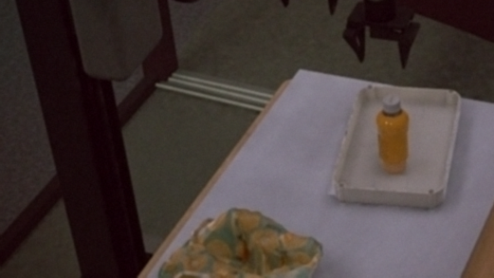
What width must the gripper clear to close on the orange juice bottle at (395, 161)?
0.2 ft

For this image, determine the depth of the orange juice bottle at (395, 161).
7.5 ft

